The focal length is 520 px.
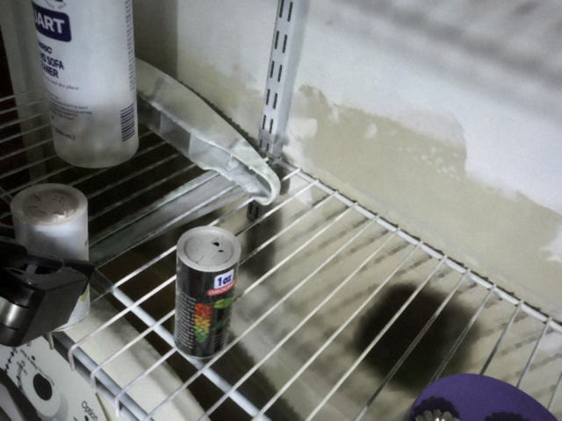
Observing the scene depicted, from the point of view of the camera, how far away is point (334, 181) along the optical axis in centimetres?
57.7

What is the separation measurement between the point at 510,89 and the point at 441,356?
1.046 ft

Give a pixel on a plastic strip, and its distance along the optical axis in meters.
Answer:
(219, 144), 0.515 meters

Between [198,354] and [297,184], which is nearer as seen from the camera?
[198,354]

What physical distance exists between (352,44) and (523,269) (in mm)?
264

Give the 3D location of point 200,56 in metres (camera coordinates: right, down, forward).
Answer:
(-0.096, -0.185, 0.621)

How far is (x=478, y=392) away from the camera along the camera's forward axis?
0.270 m

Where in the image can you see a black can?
(209,295)

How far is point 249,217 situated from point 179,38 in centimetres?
23.7

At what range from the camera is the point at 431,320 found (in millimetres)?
422

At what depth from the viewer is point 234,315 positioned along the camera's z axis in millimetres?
833

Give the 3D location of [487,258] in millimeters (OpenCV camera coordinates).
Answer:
(199, 46, 499)

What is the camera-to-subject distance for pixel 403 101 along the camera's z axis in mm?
481

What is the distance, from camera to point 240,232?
46.7cm

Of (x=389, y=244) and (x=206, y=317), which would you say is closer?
(x=206, y=317)

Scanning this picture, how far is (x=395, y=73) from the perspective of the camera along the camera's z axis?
47.4 cm

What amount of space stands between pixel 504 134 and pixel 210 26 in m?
0.342

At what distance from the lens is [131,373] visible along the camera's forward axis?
0.517m

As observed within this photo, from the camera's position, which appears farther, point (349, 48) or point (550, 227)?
point (349, 48)

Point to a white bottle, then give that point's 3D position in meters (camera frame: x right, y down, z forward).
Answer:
(72, 32), at (-0.168, -0.144, 0.416)
